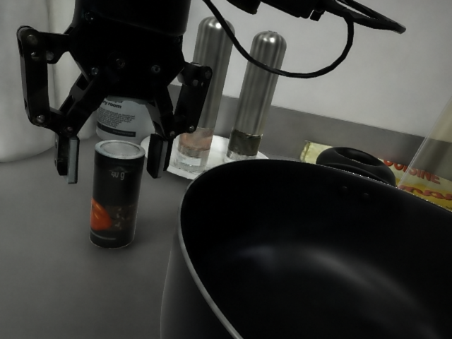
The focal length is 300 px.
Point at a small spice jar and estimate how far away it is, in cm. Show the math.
Pixel: (109, 214)
Opposite edges: (91, 204), (137, 209)
Size in pixels = sqrt((137 - 91)**2 + (209 - 204)**2) = 46 px
True size ~ 3.9 cm
Depth = focal length * true size / size in pixels = 300 * 3.9 / 46 = 25.4 cm
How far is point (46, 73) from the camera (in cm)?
18.8
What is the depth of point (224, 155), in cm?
57.1
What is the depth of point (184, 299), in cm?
12.6
